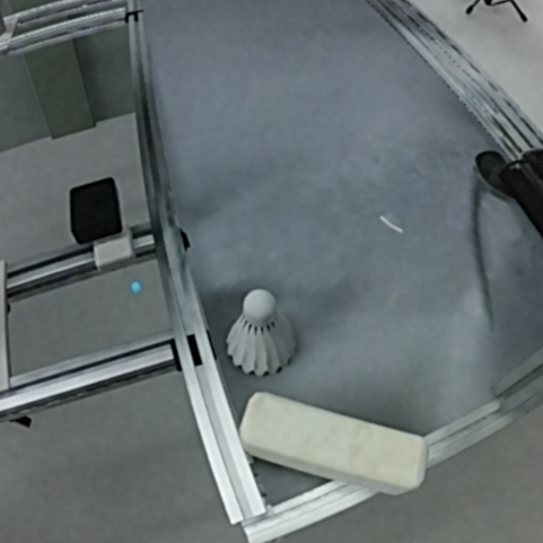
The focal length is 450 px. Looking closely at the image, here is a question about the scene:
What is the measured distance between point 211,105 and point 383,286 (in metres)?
0.356

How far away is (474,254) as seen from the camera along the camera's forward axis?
1.575 ft

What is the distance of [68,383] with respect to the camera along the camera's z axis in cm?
38.2

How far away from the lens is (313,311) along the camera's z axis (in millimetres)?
439

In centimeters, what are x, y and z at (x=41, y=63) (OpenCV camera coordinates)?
(-86.3, -74.1, 139.8)

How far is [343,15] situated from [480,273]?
611 millimetres

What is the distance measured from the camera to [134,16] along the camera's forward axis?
30.51 inches

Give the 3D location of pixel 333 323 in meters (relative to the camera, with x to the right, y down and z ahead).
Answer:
(0.060, 0.050, 0.432)

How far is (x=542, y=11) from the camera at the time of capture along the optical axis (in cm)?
94.5

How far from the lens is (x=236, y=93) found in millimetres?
627

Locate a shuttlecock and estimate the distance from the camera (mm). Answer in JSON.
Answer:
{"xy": [251, 358], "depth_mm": 389}

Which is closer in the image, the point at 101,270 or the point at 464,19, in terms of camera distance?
the point at 101,270

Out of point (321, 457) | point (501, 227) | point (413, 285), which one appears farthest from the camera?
point (501, 227)

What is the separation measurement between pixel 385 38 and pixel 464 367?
0.624 metres

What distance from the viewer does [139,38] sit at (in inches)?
28.80

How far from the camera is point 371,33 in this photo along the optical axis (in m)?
0.751

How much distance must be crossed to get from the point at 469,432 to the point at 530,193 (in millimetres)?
336
